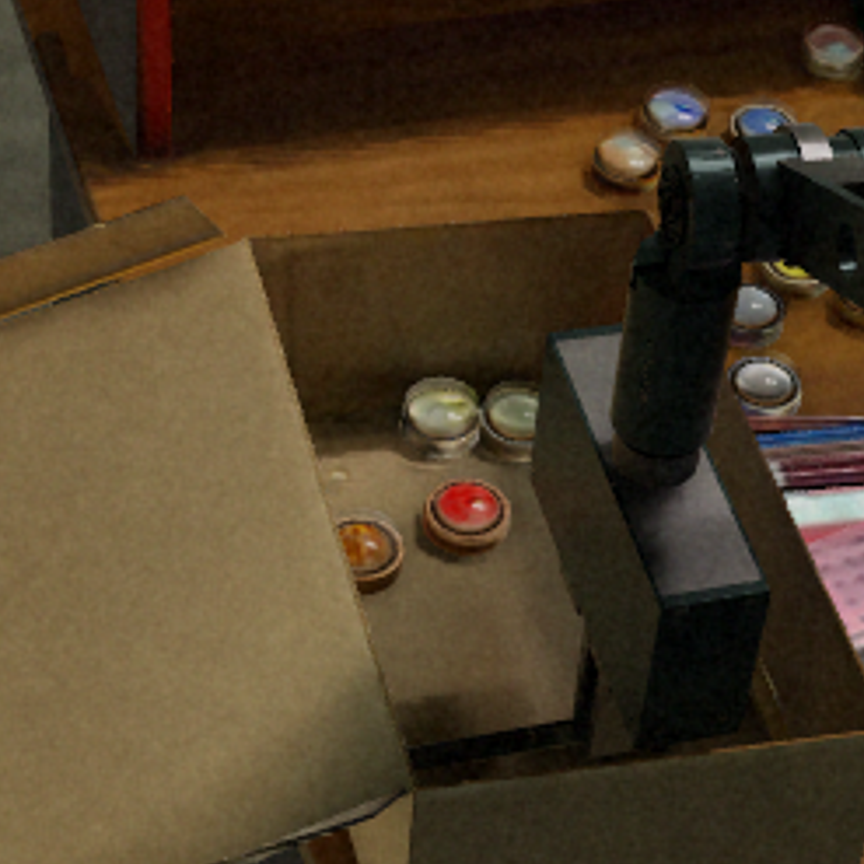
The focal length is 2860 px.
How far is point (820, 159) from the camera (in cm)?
100.6
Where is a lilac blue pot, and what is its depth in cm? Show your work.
Position in the image: (683, 103)
Edge pixels: (643, 106), (710, 106)
Span in the image = 710 - 643 = 67 px
Real span ≈ 3.7 cm
Distance = focal length * real span / span in the image = 2860 * 3.7 / 67 = 157.9 cm
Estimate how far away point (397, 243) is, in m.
1.288
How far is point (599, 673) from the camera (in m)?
1.147
